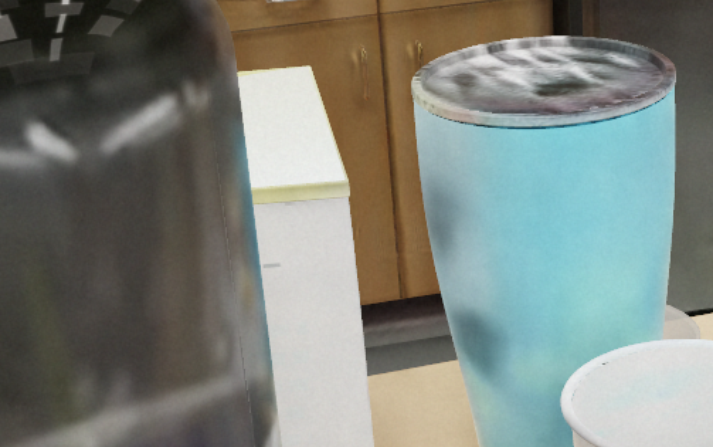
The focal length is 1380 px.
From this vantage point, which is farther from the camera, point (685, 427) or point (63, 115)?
point (685, 427)

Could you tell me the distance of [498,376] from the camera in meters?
0.511

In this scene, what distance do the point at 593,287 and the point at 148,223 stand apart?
0.241m

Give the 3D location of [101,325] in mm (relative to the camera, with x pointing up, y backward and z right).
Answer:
(-20, -277, -51)

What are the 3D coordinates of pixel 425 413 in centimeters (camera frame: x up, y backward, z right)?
(-8.7, -63.3, 3.2)

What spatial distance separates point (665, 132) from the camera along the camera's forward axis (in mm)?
480

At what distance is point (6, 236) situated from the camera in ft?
0.871

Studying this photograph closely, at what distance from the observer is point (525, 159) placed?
463mm

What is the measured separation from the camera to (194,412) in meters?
0.294

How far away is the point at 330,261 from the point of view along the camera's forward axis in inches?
19.14

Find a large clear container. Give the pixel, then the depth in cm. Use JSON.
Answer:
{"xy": [125, 305], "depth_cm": 27.8}

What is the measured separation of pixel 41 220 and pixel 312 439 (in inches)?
10.39

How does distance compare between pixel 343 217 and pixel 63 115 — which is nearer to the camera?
pixel 63 115

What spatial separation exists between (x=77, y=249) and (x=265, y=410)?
0.232ft

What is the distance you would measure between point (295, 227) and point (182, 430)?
19.4 cm

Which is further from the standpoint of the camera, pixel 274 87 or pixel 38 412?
pixel 274 87

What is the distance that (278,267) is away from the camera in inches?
19.21

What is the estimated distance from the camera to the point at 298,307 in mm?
493
